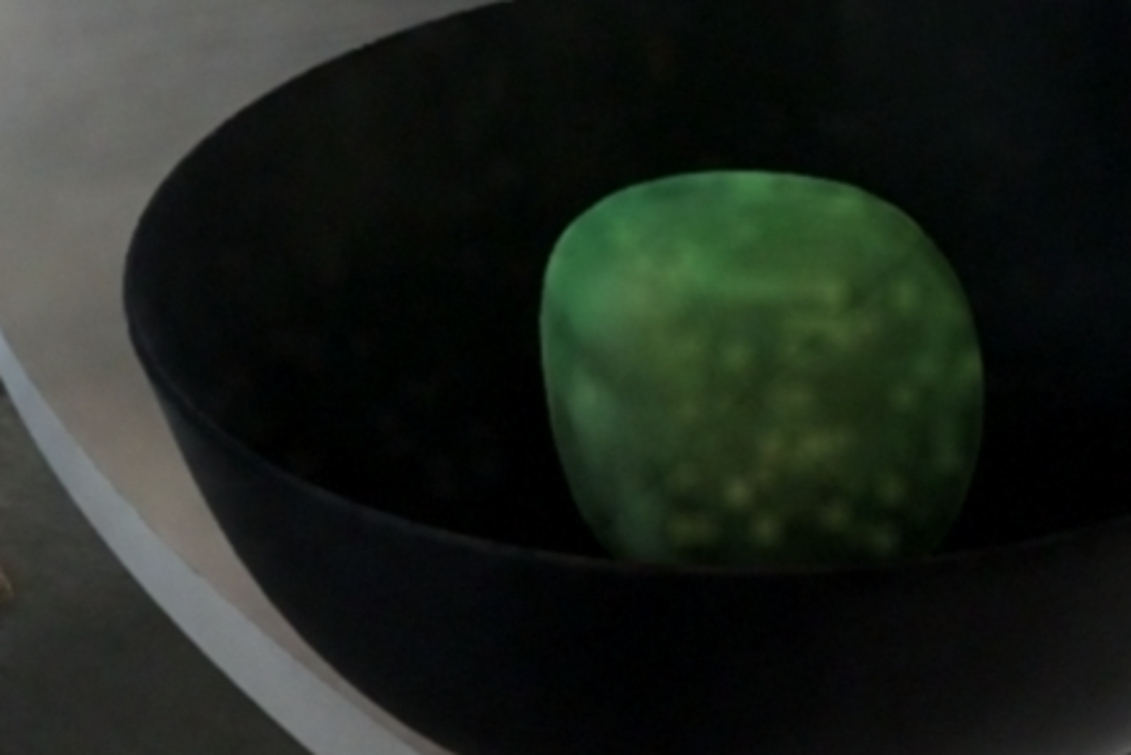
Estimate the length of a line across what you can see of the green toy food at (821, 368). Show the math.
Physical span ≈ 5.7 cm
Edges: (545, 368), (982, 368)
Span in pixels = 982 − 545 = 437 px
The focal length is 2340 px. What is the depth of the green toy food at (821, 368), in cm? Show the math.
Distance = focal length × physical span / span in pixels = 2340 × 5.7 / 437 = 30.5 cm
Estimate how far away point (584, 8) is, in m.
0.387
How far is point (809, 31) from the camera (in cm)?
38.6
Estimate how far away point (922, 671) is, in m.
0.243
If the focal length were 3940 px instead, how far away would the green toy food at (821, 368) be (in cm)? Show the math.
Distance = focal length × physical span / span in pixels = 3940 × 5.7 / 437 = 51.4 cm
